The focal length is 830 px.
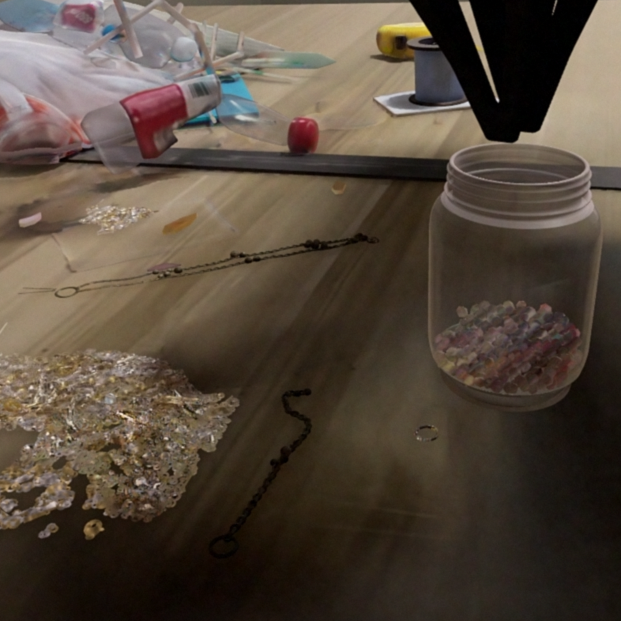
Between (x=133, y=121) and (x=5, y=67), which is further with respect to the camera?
(x=5, y=67)

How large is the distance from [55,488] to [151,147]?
0.415 m

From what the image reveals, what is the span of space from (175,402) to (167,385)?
1.7cm

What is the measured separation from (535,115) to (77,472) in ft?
0.835

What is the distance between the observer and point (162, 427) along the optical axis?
406 millimetres

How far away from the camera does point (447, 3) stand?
322 millimetres

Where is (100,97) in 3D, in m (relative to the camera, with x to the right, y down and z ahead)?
(-0.204, -0.207, 0.820)

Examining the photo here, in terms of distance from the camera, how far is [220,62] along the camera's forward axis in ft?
3.114

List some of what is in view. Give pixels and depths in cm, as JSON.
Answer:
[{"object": "long black ruler", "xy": [201, 161], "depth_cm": 76.7}, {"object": "clear jar", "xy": [535, 264], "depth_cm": 35.2}]

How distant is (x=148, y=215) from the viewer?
65.7 cm

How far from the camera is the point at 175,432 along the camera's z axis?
15.73 inches

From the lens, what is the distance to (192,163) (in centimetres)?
76.3

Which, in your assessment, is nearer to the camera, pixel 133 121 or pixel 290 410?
pixel 290 410

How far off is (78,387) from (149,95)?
0.347m

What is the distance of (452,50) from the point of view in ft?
1.069

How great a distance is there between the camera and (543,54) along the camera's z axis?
32.6 centimetres

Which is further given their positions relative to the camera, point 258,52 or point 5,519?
point 258,52

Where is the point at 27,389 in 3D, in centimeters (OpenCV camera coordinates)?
(-15.2, 4.2, 44.6)
